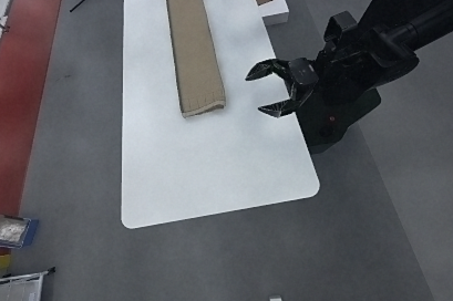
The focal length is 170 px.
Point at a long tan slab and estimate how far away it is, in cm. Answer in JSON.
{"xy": [204, 73], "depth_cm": 64.9}
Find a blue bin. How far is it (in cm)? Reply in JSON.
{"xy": [17, 226], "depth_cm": 135.5}
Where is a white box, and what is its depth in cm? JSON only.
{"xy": [274, 11], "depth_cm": 162.9}
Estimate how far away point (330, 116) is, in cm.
103.2
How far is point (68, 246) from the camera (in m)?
1.352
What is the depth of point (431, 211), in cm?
109.9
